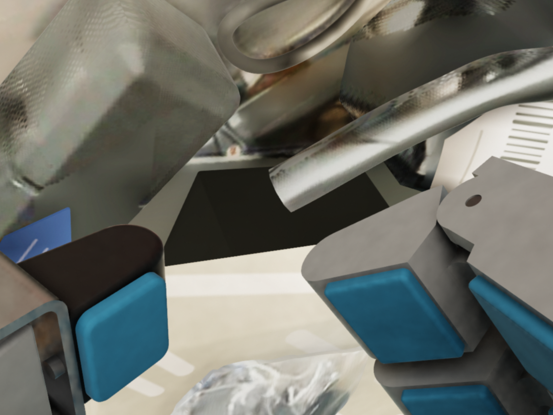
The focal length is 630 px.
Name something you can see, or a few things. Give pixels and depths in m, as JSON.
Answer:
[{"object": "long silver-grey bar", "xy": [511, 70], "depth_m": 0.276}, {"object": "grey handled scissors", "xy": [251, 7], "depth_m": 0.324}]

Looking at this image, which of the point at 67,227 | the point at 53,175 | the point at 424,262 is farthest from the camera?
the point at 67,227

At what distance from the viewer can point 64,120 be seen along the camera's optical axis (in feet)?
0.875

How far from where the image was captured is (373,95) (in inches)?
14.16

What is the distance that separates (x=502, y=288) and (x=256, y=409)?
194 mm

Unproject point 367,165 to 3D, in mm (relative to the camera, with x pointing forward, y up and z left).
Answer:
(297, 20, -43)

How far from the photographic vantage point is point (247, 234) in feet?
1.211

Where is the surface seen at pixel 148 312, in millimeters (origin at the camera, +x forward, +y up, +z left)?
(115, -19, 23)

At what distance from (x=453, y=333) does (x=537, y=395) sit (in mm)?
27

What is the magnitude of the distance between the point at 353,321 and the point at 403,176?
0.770ft

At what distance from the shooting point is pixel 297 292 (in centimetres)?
27.1

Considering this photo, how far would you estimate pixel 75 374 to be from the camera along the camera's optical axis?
0.364 feet

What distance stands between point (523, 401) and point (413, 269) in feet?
0.137

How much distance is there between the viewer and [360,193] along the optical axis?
424 mm

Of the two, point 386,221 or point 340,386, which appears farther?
point 340,386

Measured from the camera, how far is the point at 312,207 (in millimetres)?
402

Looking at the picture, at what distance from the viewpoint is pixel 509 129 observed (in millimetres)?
302

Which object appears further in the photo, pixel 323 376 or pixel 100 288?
pixel 323 376
